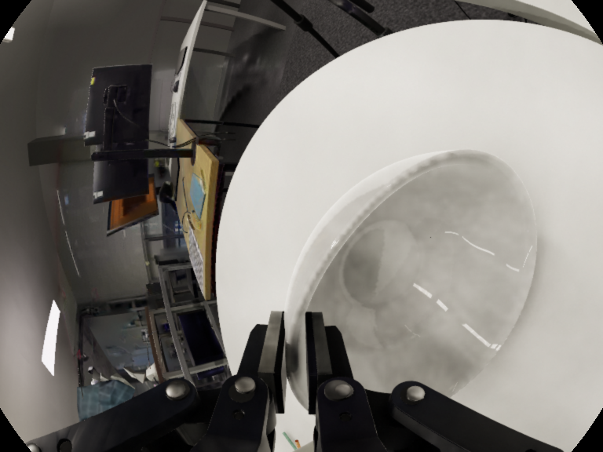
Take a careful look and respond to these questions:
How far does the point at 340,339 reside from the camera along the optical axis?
0.080 meters

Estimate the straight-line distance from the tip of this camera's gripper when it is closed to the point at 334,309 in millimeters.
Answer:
60

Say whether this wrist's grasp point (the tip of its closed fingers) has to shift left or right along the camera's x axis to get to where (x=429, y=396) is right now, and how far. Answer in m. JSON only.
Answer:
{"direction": "right", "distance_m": 0.035}

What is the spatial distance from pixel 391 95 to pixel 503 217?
14.8cm

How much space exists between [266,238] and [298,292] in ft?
1.127

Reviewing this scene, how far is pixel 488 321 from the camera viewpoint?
12.3 centimetres

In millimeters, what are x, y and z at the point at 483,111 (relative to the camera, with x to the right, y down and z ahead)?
(132, -84, 128)

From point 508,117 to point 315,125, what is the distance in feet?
0.717

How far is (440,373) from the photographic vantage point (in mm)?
125

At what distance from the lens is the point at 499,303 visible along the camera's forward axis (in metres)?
0.119

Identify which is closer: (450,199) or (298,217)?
(450,199)

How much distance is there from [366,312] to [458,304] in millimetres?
72

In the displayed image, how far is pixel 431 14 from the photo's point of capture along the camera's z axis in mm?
666

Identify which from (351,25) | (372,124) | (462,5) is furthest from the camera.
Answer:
(351,25)

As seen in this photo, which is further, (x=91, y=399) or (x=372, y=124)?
(x=91, y=399)

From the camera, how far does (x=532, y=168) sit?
0.105 m

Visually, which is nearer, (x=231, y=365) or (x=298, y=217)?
(x=298, y=217)

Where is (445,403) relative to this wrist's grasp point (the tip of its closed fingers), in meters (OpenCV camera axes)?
(0.038, -0.001, -0.058)

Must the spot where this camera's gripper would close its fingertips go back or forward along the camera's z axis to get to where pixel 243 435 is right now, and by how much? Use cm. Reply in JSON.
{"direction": "back", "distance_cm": 6.1}

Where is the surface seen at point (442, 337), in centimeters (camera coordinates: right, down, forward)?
(10.4, 8.2, 14.5)

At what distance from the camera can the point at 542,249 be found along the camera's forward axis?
103 mm

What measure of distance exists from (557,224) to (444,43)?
16.4cm

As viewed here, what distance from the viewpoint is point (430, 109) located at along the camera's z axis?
0.536 feet

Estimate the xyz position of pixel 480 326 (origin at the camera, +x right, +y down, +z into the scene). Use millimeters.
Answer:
(125, 70, 127)

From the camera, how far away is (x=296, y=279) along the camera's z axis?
8.2 centimetres

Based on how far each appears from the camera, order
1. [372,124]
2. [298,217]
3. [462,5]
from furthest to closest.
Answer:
[462,5]
[298,217]
[372,124]

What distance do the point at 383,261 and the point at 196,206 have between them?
2.816ft
